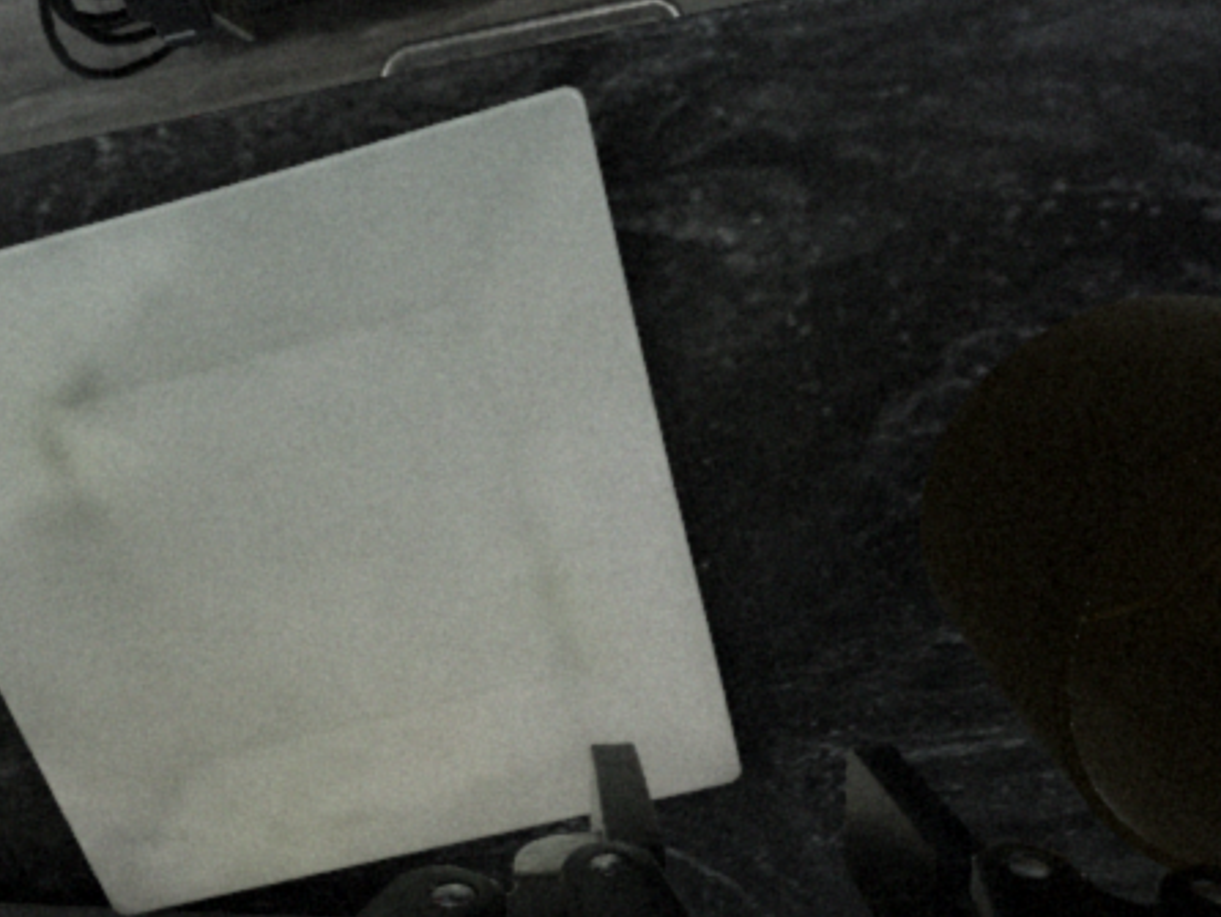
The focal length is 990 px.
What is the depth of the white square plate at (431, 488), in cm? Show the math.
Actual span ~ 18.0 cm
Opposite edges: (191, 197), (380, 858)
Span in pixels = sqrt((380 - 191)**2 + (858 - 197)**2) = 687 px
Distance = focal length * actual span / span in pixels = 990 * 18.0 / 687 = 25.9 cm
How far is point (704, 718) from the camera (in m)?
0.27
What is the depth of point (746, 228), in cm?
23.7
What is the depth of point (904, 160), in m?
0.23
